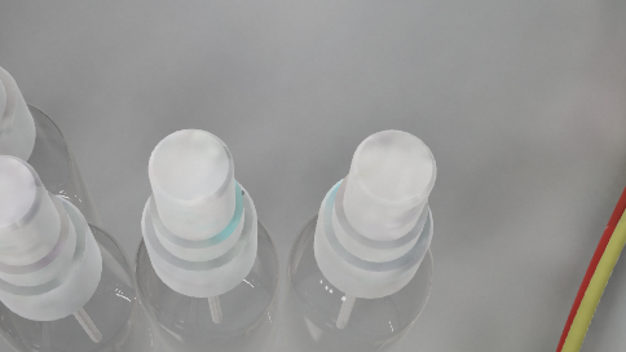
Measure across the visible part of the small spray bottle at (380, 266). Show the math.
Actual size ≈ 3.0 cm
Edge pixels: (305, 221), (429, 297)
Size in pixels = √((429 - 305)² + (297 - 221)²) = 145 px
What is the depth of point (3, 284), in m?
0.174
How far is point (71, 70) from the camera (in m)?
0.279
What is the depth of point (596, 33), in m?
0.284
